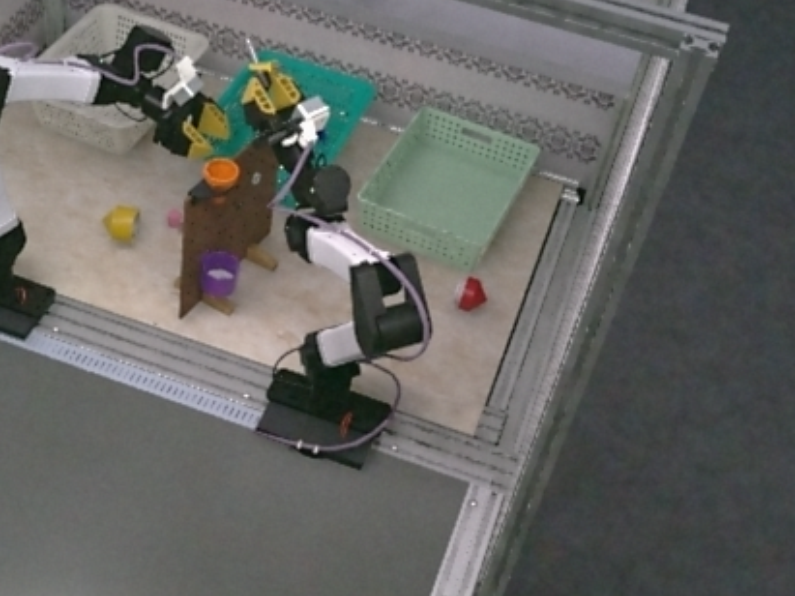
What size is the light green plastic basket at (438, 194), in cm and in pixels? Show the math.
Physical size ~ 26.4 cm
Edges: (381, 161), (508, 211)
Size in the image = sqrt((508 - 381)**2 + (211 - 161)**2) = 136 px
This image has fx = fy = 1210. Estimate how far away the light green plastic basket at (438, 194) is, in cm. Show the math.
Depth = focal length * physical size / size in the image = 1210 * 26.4 / 136 = 234.9 cm
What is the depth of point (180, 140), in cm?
195.5
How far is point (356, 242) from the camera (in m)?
1.699
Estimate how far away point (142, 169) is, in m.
2.350
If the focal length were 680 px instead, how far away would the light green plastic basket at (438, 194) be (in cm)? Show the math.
Depth = focal length * physical size / size in the image = 680 * 26.4 / 136 = 132.0 cm
